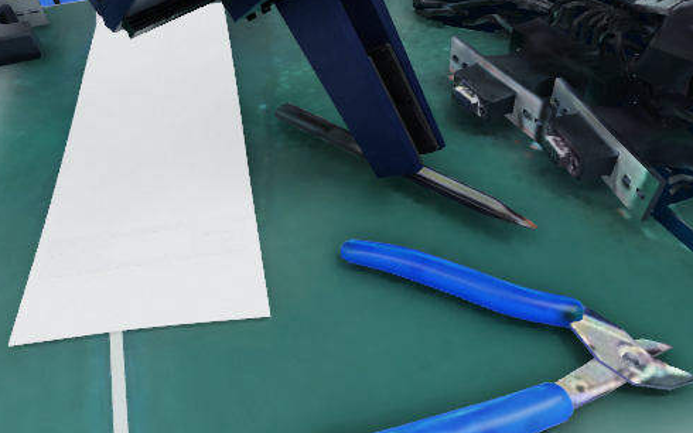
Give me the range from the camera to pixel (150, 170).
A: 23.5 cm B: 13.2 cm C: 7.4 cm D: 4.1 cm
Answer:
A
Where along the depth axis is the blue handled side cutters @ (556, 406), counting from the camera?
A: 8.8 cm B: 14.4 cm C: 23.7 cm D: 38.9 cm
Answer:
B
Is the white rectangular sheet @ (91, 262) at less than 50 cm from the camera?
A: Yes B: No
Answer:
A
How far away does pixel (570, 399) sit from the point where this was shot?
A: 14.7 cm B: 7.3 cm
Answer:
A
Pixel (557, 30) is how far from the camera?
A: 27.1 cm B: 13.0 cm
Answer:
A
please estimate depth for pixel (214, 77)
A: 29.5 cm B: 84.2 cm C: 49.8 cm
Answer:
A
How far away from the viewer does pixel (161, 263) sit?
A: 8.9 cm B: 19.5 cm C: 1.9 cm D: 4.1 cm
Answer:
B
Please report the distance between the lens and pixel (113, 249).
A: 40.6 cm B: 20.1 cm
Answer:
B
